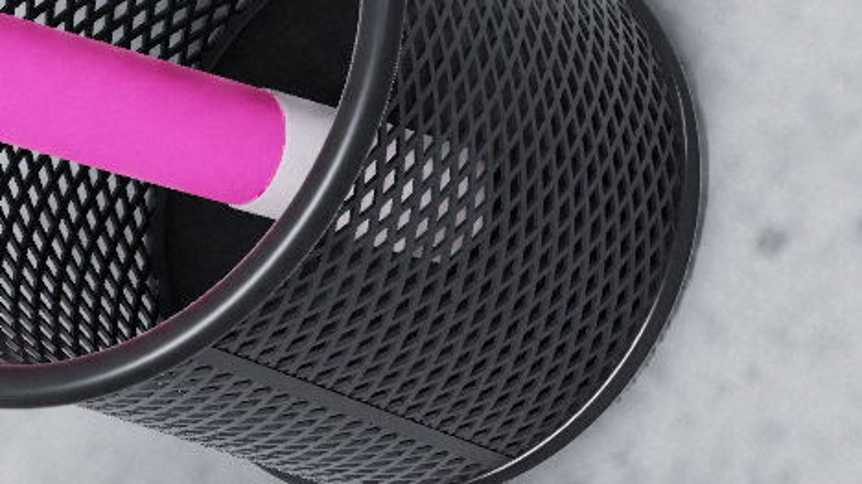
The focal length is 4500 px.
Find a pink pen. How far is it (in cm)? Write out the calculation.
Location: (139, 115)
Opposite edges: (115, 172), (148, 55)
Apparent size = √((148 - 115)² + (172 - 55)²) = 122 px
Physical size ≈ 1.5 cm
Distance from the camera = focal length · physical size / apparent size = 4500 · 1.5 / 122 = 55.3 cm
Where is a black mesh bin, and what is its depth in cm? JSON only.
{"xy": [238, 313], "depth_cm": 51.1}
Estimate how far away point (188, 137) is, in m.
0.570
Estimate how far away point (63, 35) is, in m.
0.562
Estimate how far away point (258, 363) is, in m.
0.535
